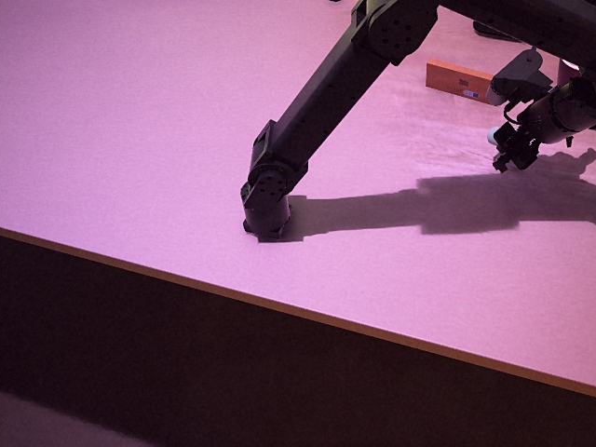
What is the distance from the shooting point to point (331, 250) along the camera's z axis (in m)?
0.959

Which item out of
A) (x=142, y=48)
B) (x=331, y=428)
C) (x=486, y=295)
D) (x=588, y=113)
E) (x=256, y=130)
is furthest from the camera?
(x=331, y=428)

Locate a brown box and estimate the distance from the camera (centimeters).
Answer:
[473, 88], 111.2 centimeters

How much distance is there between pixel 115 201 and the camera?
106.1 centimetres

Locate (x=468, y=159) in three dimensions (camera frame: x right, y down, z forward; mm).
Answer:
(251, -94, 1045)

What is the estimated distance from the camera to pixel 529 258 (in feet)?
3.013

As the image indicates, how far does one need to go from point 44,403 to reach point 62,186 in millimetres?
811

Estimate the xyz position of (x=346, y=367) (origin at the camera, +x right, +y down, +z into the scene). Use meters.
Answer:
(0.115, 0.339, 1.679)

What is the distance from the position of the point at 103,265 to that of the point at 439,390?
3.128 feet

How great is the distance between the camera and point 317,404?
1.625 m

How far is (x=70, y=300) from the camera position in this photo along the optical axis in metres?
1.892

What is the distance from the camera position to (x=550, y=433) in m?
1.525

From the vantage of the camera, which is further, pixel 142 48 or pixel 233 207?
pixel 142 48

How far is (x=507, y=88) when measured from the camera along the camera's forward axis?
2.766ft

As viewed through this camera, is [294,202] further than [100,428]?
No

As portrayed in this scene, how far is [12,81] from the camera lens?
1285 mm

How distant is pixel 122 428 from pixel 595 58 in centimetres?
130.9

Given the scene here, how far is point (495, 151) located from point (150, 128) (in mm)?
545
